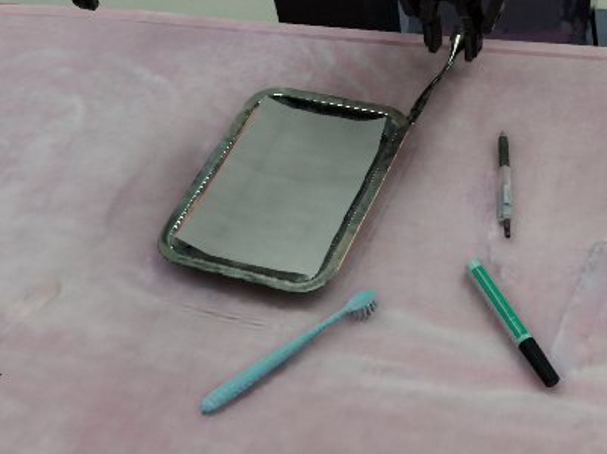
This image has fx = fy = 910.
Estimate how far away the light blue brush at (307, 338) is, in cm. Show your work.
Physical span: about 18.0 cm
Edges: (199, 404), (375, 297)
Apparent span = sqrt((375 - 199)^2 + (404 - 297)^2) = 206 px
Distance = focal length * physical span / apparent span = 910 * 18.0 / 206 = 79.5 cm
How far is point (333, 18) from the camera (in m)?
1.33
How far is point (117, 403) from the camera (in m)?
0.80
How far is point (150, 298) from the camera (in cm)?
86.3
